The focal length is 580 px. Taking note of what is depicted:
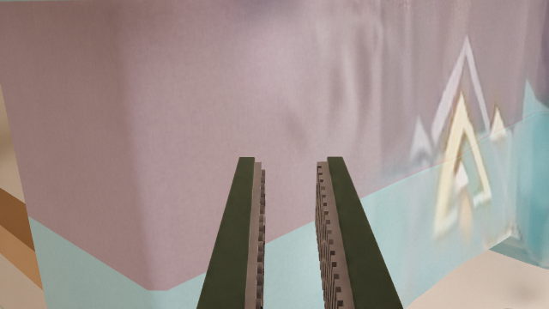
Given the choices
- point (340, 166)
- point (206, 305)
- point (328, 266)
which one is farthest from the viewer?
point (340, 166)

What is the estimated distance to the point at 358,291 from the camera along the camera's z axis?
0.378 ft

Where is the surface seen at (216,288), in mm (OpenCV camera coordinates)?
(-12, 27, 116)

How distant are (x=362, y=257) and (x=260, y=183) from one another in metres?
0.042

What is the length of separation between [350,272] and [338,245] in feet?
0.036

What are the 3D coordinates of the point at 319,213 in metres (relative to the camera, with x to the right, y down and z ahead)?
(0.013, 0.016, 0.160)

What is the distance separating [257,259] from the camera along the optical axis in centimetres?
13.0

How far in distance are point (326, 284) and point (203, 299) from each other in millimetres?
37

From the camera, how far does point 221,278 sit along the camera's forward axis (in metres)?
0.119

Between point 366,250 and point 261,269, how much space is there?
2.4cm

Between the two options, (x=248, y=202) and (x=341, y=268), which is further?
(x=248, y=202)

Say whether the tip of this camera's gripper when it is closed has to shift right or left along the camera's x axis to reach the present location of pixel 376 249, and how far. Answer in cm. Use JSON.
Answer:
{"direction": "right", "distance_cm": 1.8}

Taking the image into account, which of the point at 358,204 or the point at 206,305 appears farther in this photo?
the point at 358,204

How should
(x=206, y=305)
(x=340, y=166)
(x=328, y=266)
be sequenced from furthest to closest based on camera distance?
(x=340, y=166)
(x=328, y=266)
(x=206, y=305)

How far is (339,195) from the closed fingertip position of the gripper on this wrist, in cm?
2.6

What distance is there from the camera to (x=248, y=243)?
0.428 feet

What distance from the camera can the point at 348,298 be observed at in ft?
0.376

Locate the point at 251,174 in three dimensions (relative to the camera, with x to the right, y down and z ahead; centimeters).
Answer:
(-0.6, 0.6, 16.0)

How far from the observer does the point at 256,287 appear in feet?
0.389

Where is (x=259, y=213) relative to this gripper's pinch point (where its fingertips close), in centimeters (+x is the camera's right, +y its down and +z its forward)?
(-0.9, 0.2, -2.7)

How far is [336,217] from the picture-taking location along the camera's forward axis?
142 millimetres

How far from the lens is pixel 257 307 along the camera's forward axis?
11.6cm

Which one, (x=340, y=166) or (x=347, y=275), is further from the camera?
(x=340, y=166)

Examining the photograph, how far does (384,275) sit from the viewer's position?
12.0cm
